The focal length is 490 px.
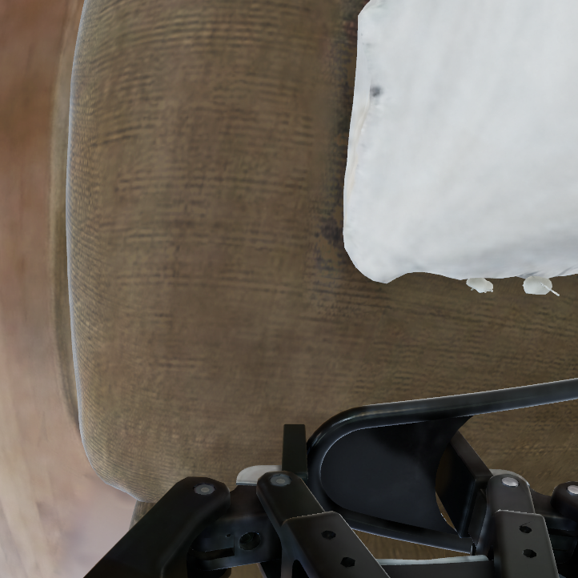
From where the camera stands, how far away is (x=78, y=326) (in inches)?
11.50

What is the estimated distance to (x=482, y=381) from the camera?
0.28 m

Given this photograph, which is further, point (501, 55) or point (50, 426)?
point (50, 426)

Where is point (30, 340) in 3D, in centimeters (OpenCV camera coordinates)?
(-46.9, 8.0, 80.2)

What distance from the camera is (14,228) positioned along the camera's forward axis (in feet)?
2.38

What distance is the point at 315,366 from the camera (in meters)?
0.27

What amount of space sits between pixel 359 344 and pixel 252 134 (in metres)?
0.13

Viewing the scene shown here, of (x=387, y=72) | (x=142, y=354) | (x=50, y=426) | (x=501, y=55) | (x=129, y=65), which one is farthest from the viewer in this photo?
(x=50, y=426)

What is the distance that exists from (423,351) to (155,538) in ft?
0.70

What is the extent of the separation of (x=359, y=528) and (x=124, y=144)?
0.671ft

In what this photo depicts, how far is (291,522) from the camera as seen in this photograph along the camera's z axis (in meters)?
0.09

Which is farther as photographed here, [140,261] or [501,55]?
[140,261]

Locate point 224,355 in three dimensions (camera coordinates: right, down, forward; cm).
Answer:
(-3.5, 3.6, 26.3)

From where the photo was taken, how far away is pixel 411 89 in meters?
0.16

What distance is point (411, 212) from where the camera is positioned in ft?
0.58

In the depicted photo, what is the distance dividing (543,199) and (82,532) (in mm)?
1185

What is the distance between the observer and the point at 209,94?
0.21 meters
